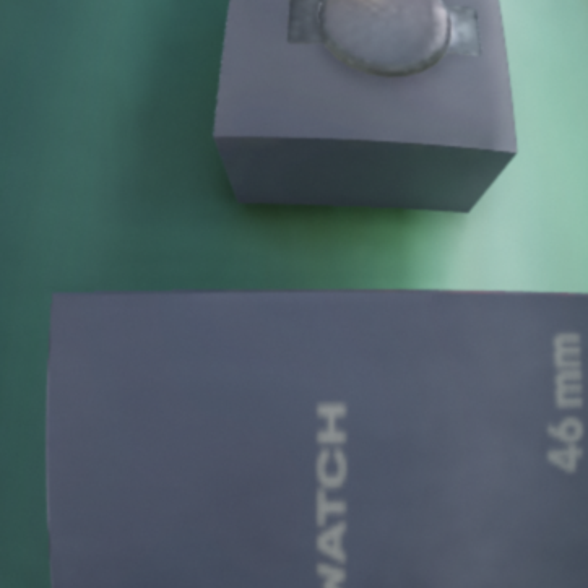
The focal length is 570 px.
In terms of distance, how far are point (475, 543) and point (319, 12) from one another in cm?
15.6

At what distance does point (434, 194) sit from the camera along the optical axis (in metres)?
0.198

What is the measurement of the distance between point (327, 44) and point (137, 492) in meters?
0.141

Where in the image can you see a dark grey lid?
(428, 554)

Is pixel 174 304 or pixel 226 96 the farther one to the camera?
pixel 226 96

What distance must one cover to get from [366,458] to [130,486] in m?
0.035

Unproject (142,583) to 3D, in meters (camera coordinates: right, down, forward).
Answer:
(-0.023, 0.043, 0.077)

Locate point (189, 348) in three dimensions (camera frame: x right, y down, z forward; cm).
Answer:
(-1.6, 0.8, 8.4)

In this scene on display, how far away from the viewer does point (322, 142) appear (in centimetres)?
16.3

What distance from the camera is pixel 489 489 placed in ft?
0.255

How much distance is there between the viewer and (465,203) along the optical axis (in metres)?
0.205

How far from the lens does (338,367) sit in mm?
82

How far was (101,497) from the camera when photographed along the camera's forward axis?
7.9 cm

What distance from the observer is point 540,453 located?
78 mm

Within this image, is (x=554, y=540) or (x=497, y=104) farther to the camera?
(x=497, y=104)

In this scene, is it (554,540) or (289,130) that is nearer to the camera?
(554,540)

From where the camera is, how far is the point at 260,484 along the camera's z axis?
79mm
